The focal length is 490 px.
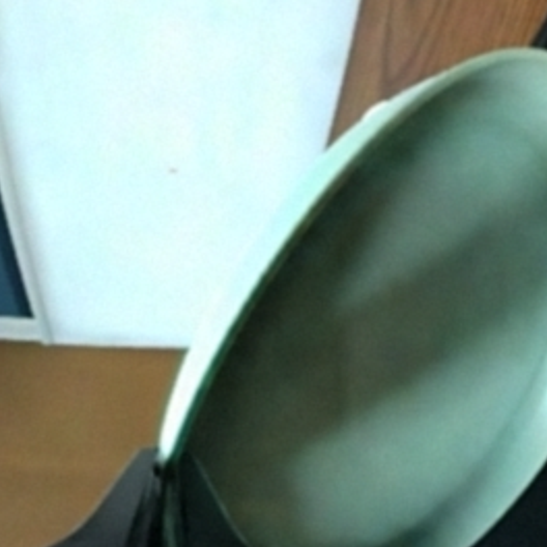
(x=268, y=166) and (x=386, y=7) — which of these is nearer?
(x=386, y=7)

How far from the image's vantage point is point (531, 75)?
0.325ft

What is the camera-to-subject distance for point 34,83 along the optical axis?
41.3 cm

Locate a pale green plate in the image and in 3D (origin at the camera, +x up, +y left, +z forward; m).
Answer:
[349,297], at (-0.005, -0.016, 0.104)

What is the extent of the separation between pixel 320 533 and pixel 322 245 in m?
0.097

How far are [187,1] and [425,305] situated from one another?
0.382m

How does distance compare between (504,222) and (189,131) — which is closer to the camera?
(504,222)

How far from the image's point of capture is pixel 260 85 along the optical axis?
464 millimetres

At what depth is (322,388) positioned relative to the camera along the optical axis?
0.110 meters

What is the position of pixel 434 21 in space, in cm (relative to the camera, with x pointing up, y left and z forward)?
(16.8, -11.8, 29.5)

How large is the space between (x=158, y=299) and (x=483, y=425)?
0.573m

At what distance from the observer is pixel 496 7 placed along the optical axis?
230 mm

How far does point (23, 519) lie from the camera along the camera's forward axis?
21.25 inches

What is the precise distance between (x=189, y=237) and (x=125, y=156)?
14.3 cm

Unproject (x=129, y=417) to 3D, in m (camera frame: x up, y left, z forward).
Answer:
(-0.218, 0.208, 0.683)

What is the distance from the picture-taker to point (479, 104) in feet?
0.354

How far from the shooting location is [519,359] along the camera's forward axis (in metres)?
0.164

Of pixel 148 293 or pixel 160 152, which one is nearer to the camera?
pixel 160 152
